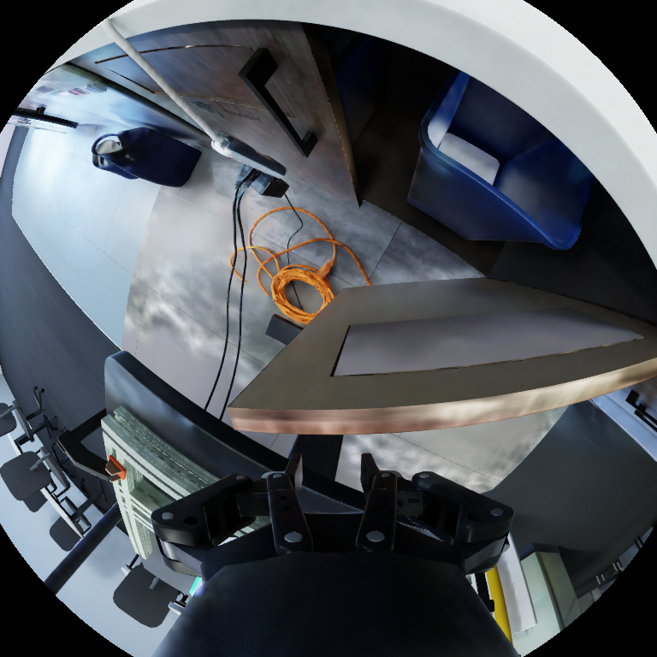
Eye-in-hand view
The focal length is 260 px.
Prompt: Tell me the distance between the camera and the white power cord at pixel column 174, row 94. (Unit: cm) Return JSON.
Response: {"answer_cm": 17.2}

Prompt: Of the black cable at pixel column 250, row 174 and the cabinet door at pixel column 559, row 343, which has the smaller depth? Return JSON.
Response: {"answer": "cabinet door"}

Prompt: Depth of the surface at column 183, row 531 from the viewer? (Unit: cm) Return JSON.
Response: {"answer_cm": 6.1}

Prompt: Between the dark blue bag at pixel column 152, row 160 and the surface at column 523, row 159, which is further from where the shot was taken? Return JSON.
Response: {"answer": "dark blue bag at pixel column 152, row 160"}

